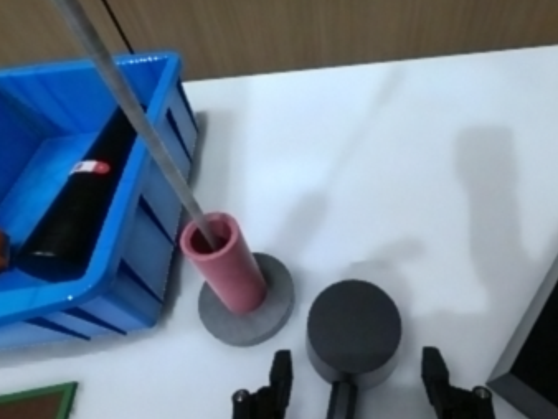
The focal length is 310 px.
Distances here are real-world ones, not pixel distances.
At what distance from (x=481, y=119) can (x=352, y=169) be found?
15.0cm

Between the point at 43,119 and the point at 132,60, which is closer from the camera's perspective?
the point at 132,60

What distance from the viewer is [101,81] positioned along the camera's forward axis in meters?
0.327

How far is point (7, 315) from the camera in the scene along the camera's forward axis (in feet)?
0.533

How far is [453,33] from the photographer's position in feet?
1.169

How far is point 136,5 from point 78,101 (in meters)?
0.121

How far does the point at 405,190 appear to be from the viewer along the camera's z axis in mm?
253

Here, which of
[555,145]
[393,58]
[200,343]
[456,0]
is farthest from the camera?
[393,58]

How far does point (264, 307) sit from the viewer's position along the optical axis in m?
0.201

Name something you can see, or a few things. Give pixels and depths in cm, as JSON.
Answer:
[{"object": "holder", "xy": [258, 286], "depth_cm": 19.0}, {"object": "pan", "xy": [349, 334], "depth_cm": 16.4}]

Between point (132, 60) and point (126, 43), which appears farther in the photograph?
point (126, 43)

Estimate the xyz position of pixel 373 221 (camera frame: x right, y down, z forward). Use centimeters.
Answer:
(8.1, 1.0, 23.9)

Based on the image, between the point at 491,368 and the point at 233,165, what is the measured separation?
10.10 inches

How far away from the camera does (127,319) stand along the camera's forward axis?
0.204 m

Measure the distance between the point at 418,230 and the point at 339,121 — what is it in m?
0.154

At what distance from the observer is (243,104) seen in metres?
0.374

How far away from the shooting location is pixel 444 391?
123mm

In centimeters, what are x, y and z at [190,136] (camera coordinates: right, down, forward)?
(-7.7, -7.3, 33.0)
